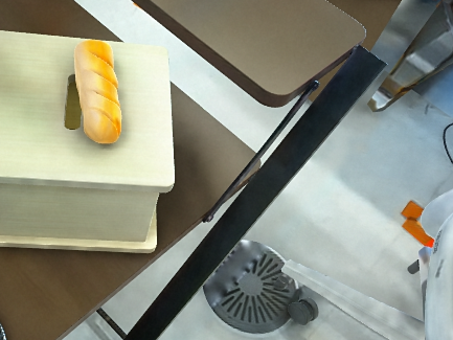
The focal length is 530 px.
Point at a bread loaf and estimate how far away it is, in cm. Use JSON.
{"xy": [102, 110], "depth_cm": 37.8}
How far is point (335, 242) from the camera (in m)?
1.338
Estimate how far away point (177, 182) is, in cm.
51.8
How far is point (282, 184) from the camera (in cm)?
52.0
